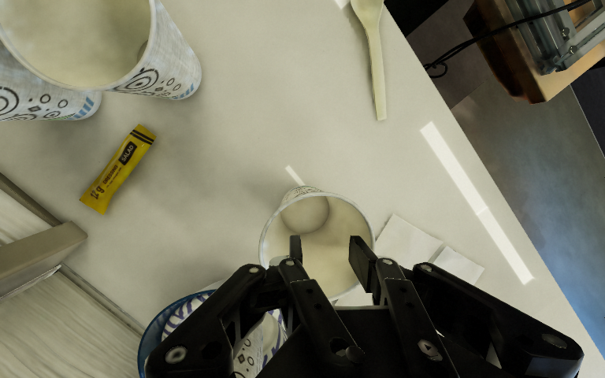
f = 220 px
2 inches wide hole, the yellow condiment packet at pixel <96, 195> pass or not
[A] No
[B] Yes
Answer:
[B] Yes
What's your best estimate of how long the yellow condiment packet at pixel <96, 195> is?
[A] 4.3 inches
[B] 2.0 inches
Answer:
[A] 4.3 inches
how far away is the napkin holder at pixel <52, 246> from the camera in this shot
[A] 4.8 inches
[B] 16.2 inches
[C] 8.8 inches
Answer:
[C] 8.8 inches
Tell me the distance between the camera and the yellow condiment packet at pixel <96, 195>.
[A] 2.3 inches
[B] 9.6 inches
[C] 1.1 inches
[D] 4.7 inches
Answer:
[B] 9.6 inches
